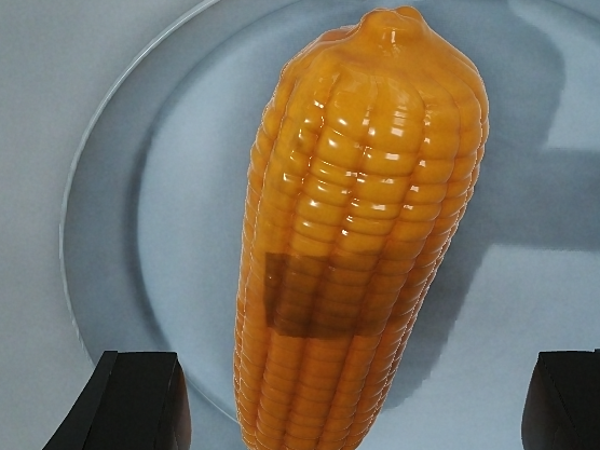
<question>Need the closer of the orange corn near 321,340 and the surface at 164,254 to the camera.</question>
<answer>the orange corn near 321,340</answer>
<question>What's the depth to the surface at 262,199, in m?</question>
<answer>Somewhere near 0.127m.</answer>
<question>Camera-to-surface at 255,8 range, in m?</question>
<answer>Looks like 0.138m.</answer>
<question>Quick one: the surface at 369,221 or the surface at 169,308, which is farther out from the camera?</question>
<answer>The surface at 169,308 is farther.</answer>
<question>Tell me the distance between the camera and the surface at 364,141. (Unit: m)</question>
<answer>Its depth is about 0.111m.</answer>
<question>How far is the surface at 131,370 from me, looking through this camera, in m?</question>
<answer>Maybe 0.104m.</answer>
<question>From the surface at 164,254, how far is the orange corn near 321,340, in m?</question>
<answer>It's about 0.065m.</answer>
